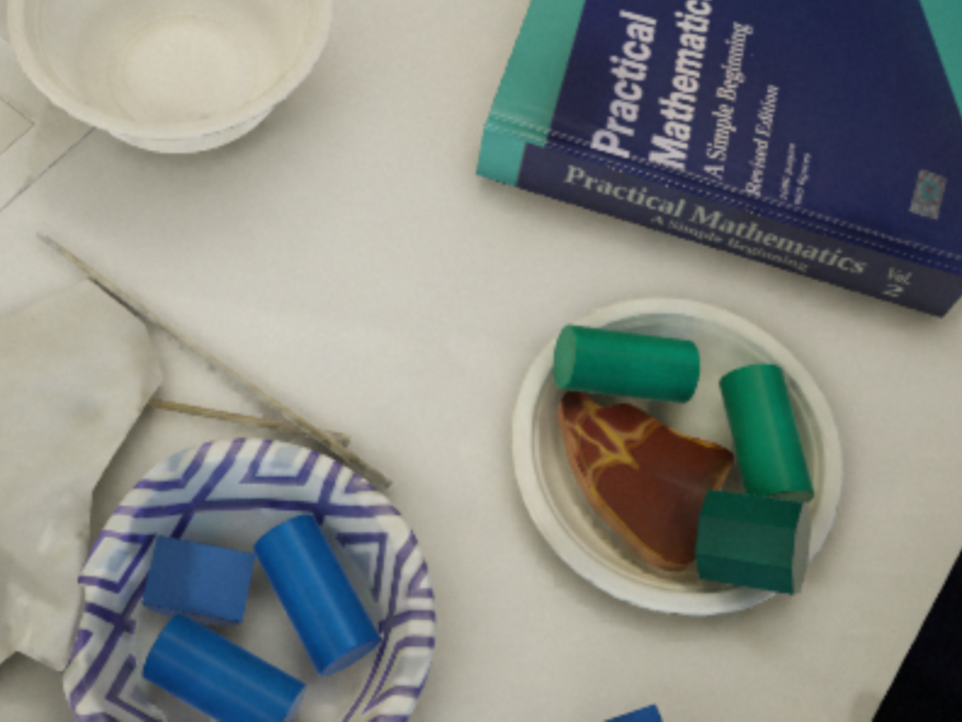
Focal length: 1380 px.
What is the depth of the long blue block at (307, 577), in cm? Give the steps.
True size: about 6.5 cm
Endpoints: (279, 523), (353, 663)
Apparent size = sqrt((353 - 279)^2 + (663 - 523)^2) = 158 px
Depth = focal length * true size / apparent size = 1380 * 6.5 / 158 = 56.8 cm
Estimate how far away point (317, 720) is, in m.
0.565
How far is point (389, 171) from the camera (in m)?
0.693
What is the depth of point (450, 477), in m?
0.620
